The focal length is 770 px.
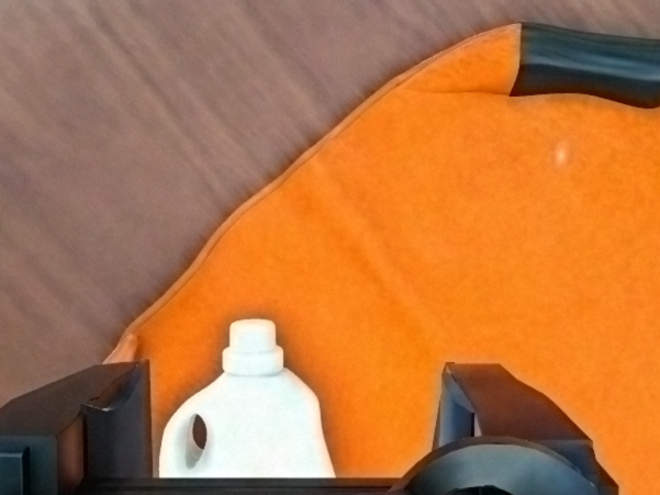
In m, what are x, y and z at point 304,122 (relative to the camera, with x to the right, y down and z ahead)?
(-0.008, -0.042, 0.253)

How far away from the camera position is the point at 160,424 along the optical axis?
26.1 cm

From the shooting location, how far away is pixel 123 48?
256 millimetres

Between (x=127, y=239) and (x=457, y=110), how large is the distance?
118 mm

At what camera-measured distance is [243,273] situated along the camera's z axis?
0.838ft

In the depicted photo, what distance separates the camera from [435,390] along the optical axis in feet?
0.833

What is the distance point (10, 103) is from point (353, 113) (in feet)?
0.382

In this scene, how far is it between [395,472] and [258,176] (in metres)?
0.108

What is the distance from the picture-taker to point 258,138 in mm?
255

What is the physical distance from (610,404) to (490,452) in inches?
6.69

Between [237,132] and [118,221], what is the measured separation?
0.051m

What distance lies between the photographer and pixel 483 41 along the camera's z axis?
0.772ft

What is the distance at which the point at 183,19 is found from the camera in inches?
9.98

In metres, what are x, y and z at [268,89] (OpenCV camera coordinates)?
(-0.020, -0.053, 0.253)

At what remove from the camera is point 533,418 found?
0.370 feet

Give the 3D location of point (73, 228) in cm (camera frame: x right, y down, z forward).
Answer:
(-8.7, -0.7, 26.3)

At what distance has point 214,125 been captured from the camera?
0.256m
